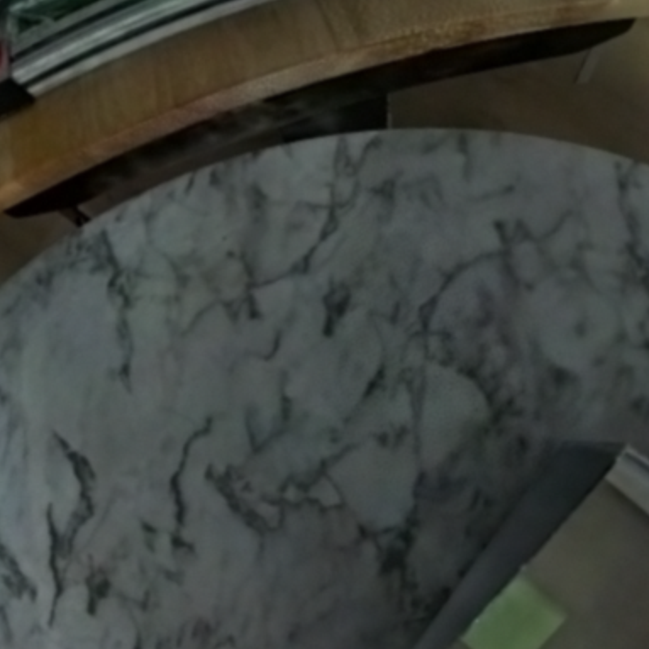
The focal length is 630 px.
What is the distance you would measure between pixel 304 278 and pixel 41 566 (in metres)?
0.243

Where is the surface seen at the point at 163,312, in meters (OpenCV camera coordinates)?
(-0.096, -0.009, 0.375)

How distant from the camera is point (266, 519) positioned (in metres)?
0.342

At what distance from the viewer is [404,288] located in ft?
1.175

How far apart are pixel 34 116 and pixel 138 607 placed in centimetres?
37.2

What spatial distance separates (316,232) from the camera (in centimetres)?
37.2

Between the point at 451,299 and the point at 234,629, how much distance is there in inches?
8.92

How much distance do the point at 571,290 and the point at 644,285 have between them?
46 mm

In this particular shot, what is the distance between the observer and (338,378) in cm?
35.3

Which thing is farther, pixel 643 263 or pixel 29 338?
pixel 29 338

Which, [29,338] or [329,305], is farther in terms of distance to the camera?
[29,338]

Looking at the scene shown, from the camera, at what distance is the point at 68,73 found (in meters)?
0.446

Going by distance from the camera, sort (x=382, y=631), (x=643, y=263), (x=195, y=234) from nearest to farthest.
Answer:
(x=382, y=631) < (x=643, y=263) < (x=195, y=234)

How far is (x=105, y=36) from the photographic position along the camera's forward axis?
423 millimetres

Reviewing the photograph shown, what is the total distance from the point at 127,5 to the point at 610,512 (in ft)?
1.551

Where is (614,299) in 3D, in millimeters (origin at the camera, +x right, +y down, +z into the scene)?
(166, -19, 342)

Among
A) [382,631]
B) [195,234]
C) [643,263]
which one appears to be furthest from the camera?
[195,234]

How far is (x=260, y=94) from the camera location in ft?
1.488

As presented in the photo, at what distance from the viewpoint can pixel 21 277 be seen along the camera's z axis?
1.296 feet

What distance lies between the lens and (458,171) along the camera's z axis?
369 millimetres

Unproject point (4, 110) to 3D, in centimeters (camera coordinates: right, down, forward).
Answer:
(-25.4, -18.0, 44.9)

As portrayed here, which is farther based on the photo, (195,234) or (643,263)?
(195,234)
